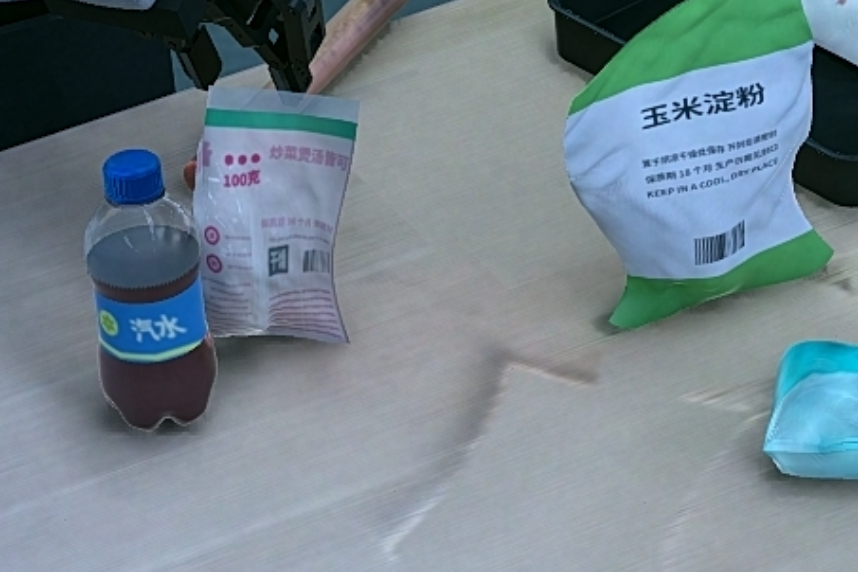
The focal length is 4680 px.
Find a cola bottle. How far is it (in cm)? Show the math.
Position in the image: (150, 288)
Edges: (96, 315), (202, 302)
Span in the image = sqrt((202 - 96)^2 + (315 - 302)^2) = 107 px
Real span: about 5.6 cm
Distance = focal length * real span / span in the image = 4680 * 5.6 / 107 = 244.9 cm
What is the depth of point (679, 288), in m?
2.562
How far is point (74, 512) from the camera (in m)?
2.440
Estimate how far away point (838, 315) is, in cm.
256.1
